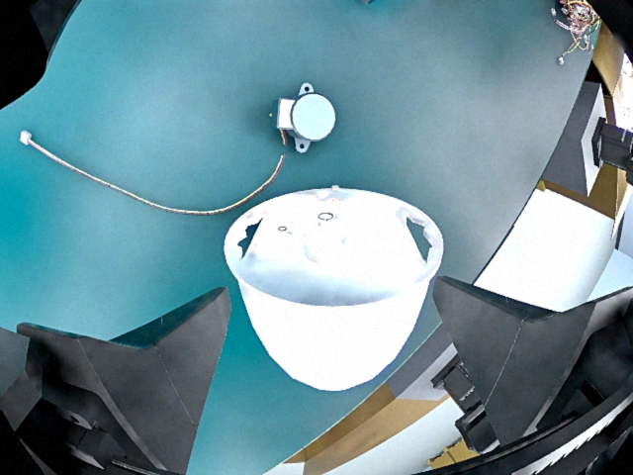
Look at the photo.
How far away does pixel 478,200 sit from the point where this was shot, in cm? approximately 20.5 cm
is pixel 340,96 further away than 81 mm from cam yes
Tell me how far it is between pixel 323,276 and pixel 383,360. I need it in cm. approximately 4.9 cm
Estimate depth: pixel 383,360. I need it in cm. approximately 10.5 cm
